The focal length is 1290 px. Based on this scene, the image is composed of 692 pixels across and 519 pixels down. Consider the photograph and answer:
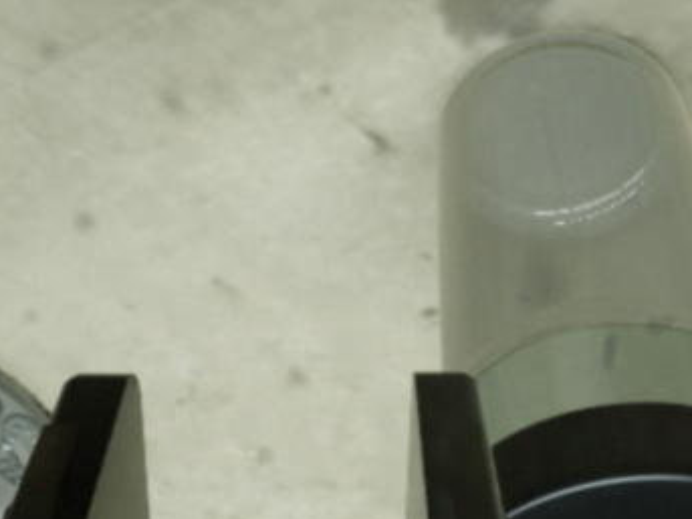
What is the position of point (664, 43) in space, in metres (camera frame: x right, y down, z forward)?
(0.057, -0.039, 0.231)

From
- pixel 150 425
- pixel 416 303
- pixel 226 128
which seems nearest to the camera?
pixel 226 128

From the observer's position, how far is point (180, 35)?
0.764 ft

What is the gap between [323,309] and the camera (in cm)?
27.4

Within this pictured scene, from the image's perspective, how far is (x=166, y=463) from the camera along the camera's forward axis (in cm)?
30.7

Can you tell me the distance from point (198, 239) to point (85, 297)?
30 mm

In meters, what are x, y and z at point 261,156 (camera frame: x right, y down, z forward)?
(-0.016, -0.020, 0.249)

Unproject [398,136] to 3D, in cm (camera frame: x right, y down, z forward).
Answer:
(1.0, -2.3, 24.5)

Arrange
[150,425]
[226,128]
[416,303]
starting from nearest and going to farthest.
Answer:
[226,128] < [416,303] < [150,425]

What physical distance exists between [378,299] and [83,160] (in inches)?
2.66

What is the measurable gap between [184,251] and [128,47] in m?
0.048

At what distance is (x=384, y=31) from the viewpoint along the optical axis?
9.10 inches

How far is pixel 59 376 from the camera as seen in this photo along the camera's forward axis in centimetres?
29.0

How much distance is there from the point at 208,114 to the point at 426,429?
14.0cm

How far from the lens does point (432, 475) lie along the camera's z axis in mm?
107

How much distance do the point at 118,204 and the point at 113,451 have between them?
0.149 meters

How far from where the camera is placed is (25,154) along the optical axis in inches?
9.88

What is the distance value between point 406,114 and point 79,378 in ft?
0.429

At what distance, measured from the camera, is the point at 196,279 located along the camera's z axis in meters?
0.270

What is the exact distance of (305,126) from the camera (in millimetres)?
245

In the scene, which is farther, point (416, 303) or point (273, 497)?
point (273, 497)
